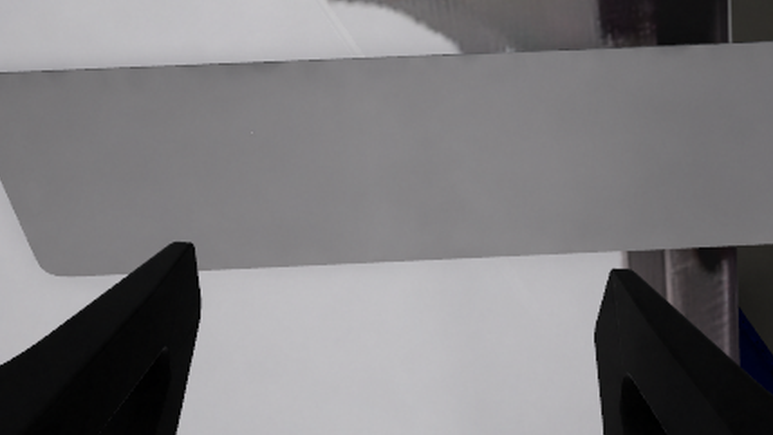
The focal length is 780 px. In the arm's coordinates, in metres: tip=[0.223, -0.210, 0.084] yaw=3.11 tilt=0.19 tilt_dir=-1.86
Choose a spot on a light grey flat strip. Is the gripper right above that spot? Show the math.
Light grey flat strip: at (625, 185)
Going straight down, the gripper lands at: (389, 23)
Error right in the image ≈ 0.085 m
Error up in the image ≈ -0.053 m
Image right, in the arm's axes = (cos(yaw), sin(yaw)) = (cos(3.11), sin(3.11)) = (-1.000, 0.032)
Image up, in the arm's axes = (-sin(yaw), cos(yaw)) = (-0.032, -1.000)
Move = error right × image right + error up × image up = 0.085 × (-1.000, 0.032) + (-0.053) × (-0.032, -1.000) = (-0.083, 0.056) m
New position = tip + move = (0.223, -0.210) + (-0.083, 0.056) = (0.140, -0.154) m
Length of the move = √((-0.083)² + 0.056²) = 0.100 m
Lined up (within 0.02 m)? 0.100 ≥ 0.02, so no
